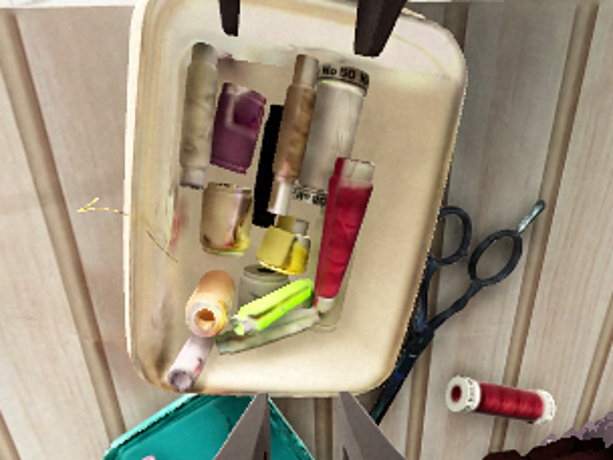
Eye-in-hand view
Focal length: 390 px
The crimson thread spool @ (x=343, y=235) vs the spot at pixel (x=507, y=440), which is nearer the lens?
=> the crimson thread spool @ (x=343, y=235)
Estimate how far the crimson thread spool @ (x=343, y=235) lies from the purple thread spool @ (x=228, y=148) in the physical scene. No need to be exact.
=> about 2in
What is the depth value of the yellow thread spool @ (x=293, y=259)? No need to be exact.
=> about 6in
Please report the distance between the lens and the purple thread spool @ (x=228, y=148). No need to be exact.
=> about 6in
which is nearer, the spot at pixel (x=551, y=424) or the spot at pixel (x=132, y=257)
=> the spot at pixel (x=132, y=257)
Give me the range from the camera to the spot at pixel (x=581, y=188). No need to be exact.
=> about 8in
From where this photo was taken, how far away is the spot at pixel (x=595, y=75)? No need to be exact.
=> about 8in
